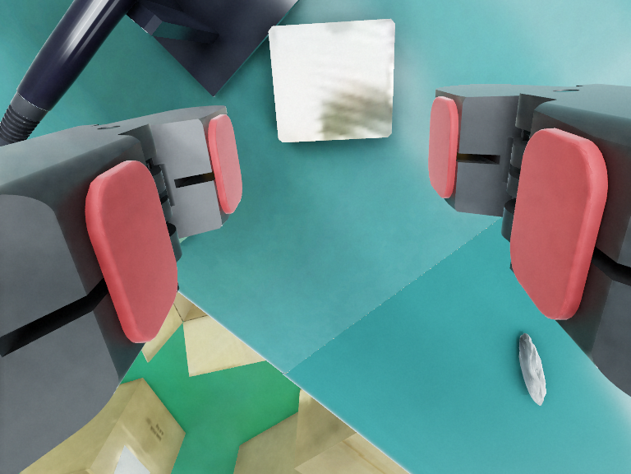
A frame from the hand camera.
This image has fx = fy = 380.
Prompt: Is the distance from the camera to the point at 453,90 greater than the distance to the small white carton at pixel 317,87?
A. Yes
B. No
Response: B

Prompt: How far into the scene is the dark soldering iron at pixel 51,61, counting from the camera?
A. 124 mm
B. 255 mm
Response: A

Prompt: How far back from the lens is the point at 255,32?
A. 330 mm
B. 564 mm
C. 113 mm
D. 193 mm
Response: D

